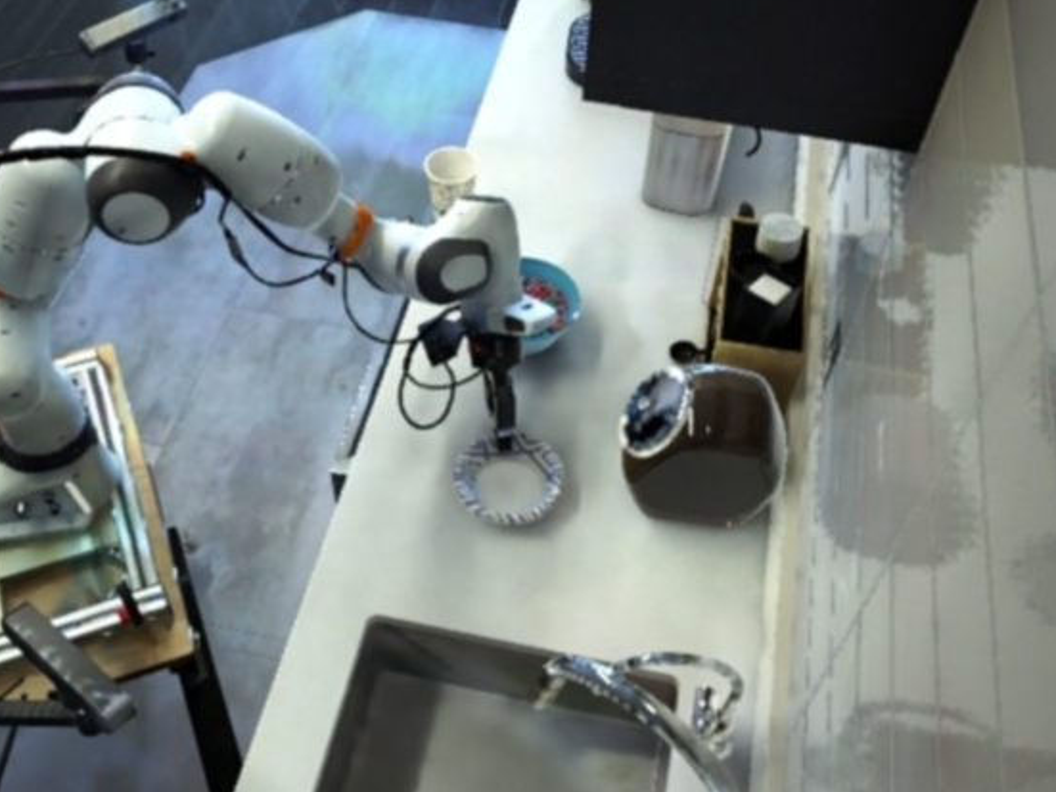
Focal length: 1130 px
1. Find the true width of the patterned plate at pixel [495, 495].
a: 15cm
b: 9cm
a: 15cm
